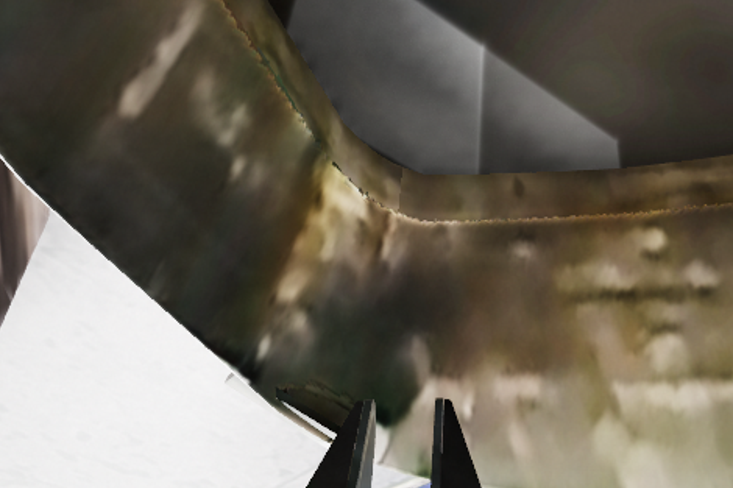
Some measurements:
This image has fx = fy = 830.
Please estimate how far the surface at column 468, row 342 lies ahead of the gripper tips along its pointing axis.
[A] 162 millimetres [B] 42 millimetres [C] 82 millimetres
[C]

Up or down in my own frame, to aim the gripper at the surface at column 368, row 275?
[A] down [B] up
[A]

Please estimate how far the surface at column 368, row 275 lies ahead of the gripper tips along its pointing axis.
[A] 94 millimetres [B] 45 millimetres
[A]

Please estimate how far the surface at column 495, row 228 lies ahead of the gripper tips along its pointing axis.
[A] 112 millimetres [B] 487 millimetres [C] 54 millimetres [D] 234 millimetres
[A]

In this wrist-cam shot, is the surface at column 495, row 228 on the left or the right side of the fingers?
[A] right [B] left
[A]

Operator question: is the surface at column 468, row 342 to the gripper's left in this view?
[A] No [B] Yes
[A]

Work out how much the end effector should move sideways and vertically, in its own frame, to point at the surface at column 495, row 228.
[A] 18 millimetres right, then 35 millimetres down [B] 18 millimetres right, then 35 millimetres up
[A]

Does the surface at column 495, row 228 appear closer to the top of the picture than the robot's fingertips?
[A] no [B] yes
[B]

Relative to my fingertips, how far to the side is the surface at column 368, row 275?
17 millimetres left.

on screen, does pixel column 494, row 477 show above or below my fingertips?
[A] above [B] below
[B]

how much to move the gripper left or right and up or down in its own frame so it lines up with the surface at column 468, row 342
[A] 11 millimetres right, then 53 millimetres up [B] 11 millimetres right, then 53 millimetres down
[B]

